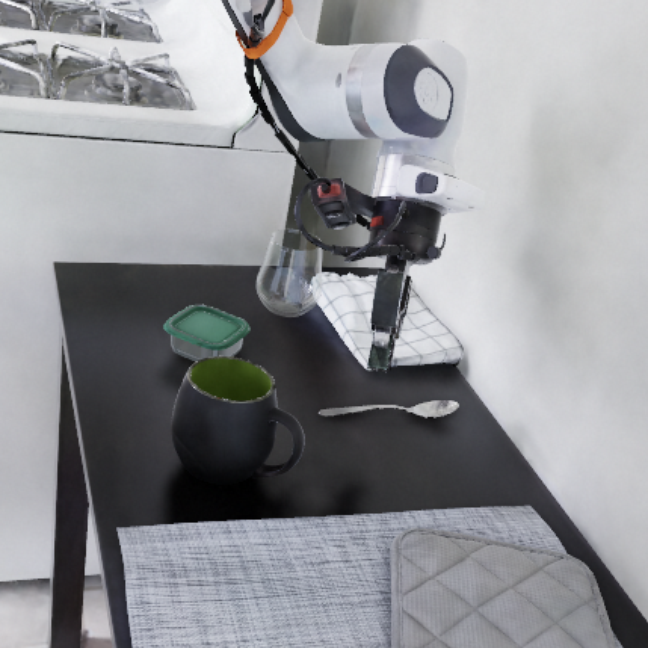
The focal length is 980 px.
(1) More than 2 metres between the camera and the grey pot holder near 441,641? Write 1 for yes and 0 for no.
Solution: 0
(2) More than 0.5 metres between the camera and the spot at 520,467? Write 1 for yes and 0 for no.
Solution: 1
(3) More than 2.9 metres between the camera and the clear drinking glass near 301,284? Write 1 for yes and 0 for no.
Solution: 0
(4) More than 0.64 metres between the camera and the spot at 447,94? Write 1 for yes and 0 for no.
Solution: 1
